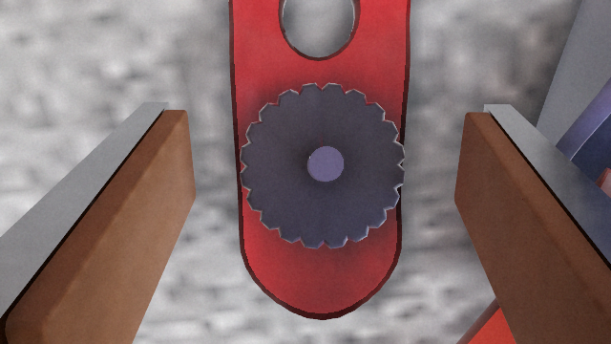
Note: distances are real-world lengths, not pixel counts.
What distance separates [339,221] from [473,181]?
0.020m

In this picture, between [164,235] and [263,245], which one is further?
[263,245]

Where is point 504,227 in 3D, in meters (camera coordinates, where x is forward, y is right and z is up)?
(0.062, 0.023, -0.006)

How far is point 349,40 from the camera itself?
0.089 metres

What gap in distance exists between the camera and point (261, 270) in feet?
0.294

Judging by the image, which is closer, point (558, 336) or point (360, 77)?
point (558, 336)

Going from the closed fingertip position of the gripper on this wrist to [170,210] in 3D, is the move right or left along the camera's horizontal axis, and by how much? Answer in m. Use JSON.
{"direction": "left", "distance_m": 0.021}

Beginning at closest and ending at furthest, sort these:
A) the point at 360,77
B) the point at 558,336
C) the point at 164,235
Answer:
the point at 558,336, the point at 164,235, the point at 360,77

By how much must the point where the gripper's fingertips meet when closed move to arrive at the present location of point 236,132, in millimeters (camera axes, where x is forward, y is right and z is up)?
(6, -14, 4)

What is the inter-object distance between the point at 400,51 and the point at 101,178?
1.98 inches

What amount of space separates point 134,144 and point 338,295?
0.139ft

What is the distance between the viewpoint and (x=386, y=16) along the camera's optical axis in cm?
8.6

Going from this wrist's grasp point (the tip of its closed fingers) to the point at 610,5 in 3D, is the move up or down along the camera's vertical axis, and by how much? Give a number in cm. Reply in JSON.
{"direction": "up", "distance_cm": 2.2}

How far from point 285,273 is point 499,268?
1.54 inches

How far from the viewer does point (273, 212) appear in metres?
0.081

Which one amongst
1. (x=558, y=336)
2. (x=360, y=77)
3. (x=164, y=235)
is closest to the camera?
(x=558, y=336)

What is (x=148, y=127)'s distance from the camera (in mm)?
72

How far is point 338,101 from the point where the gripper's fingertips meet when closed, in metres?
0.008

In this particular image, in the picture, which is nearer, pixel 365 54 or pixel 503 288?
pixel 503 288

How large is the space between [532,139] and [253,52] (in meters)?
0.044

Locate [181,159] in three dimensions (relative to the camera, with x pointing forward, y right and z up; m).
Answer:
(0.078, -0.018, 0.002)

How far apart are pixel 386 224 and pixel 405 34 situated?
0.031 m

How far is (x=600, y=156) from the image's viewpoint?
0.094m

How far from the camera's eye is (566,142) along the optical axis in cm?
8.6

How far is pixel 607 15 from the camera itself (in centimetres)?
7.9

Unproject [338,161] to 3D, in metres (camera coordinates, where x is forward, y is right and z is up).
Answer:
(0.074, 0.005, 0.002)

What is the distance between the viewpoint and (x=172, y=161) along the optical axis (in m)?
0.073
